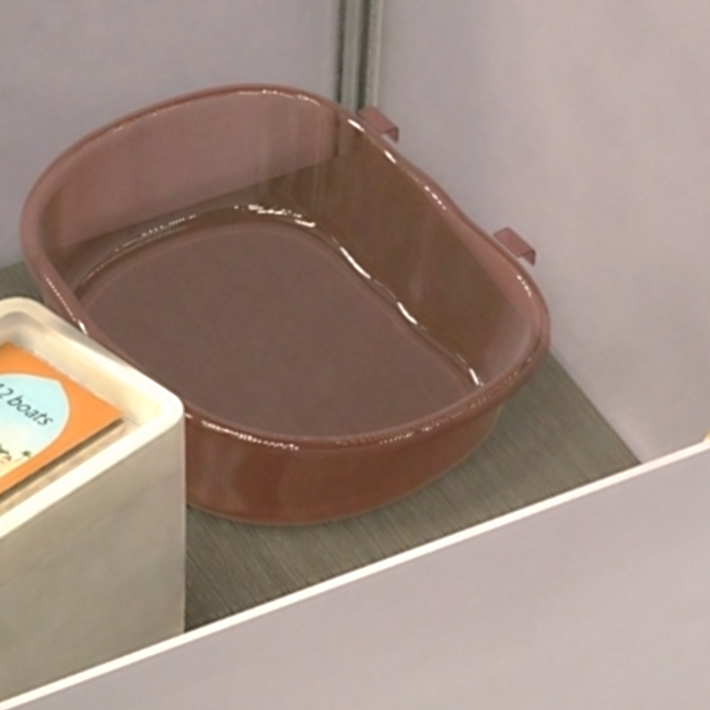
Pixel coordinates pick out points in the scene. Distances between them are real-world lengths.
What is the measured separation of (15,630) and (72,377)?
20.7 cm

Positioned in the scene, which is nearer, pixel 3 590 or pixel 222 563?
pixel 3 590

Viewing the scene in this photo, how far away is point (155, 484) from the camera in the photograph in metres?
3.044

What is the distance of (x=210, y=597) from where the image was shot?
10.791 ft

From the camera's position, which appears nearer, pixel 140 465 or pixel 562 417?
pixel 140 465

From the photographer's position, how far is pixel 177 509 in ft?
10.112

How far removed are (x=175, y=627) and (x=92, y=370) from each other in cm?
21.3

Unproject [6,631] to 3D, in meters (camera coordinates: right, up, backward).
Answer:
(-0.244, -0.193, -3.001)

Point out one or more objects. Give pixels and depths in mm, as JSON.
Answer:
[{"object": "reddish brown plastic basin", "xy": [311, 376], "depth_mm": 3463}]

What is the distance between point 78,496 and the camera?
2.980 metres

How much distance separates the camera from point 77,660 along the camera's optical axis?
3.088m

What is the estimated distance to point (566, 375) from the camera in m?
3.483

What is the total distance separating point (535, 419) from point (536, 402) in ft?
0.066

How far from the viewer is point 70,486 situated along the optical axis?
117.16 inches

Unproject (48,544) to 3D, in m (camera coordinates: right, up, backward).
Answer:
(-0.213, -0.131, -2.984)

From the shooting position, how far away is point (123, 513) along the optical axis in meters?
3.033

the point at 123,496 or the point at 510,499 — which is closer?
the point at 123,496

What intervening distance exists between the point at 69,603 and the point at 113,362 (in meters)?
0.176
